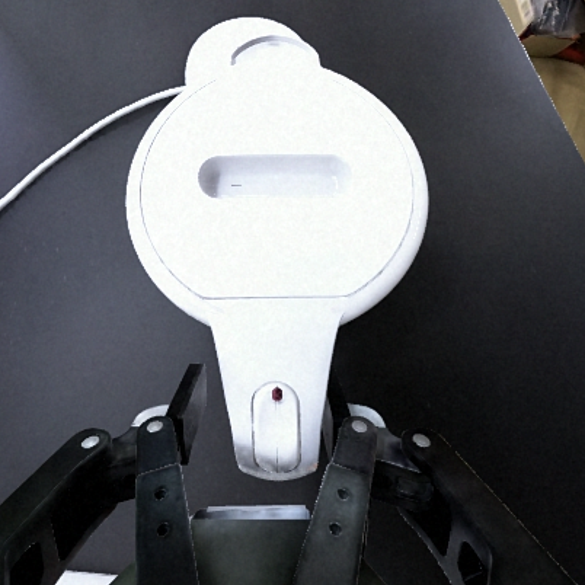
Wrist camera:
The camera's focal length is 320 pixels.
The surface at [361, 336] is positioned to the gripper's right.
The in-plane displacement between the gripper axis and the surface at [400, 550] amounts to 9.4 centimetres to the right and 15.6 centimetres down.
Only counting the approach direction, the surface at [361, 336] is forward of the fingertip plane by 10.3 centimetres.
